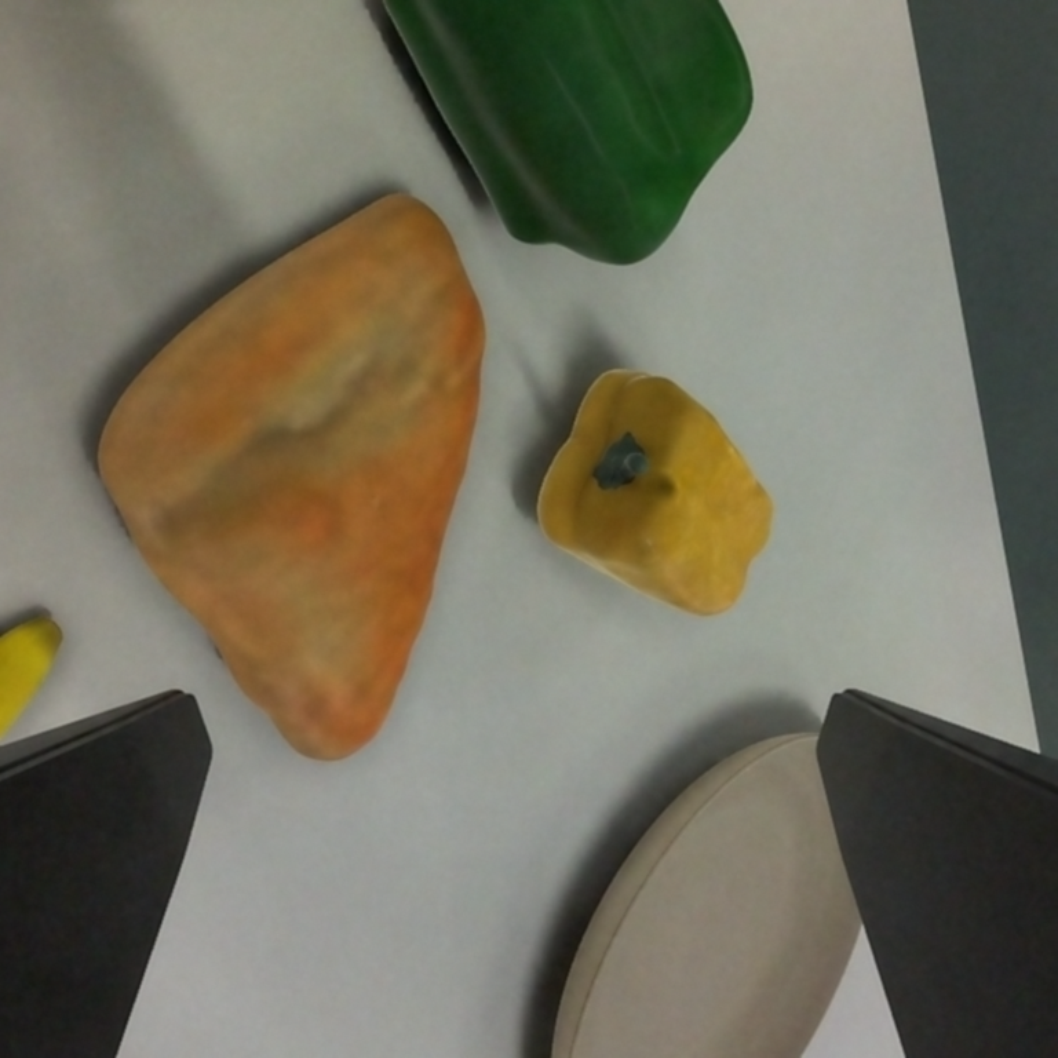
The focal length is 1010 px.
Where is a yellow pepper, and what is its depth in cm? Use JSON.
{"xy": [664, 484], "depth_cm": 28.9}
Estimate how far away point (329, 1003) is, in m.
0.327
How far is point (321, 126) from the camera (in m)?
0.248
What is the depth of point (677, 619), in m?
0.402
